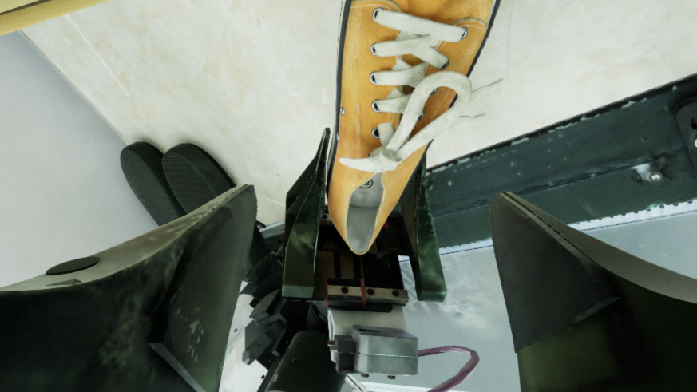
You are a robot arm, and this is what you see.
what is distance of the point at x=619, y=358 to the camera
Reply in plain English.
It's about 3 inches away.
distance camera the orange shoe at x=380, y=120
Reply in plain English.
Estimated at 10 inches.
Depth estimate for the point at x=63, y=27, please. Reply in plain English.
Around 25 inches.
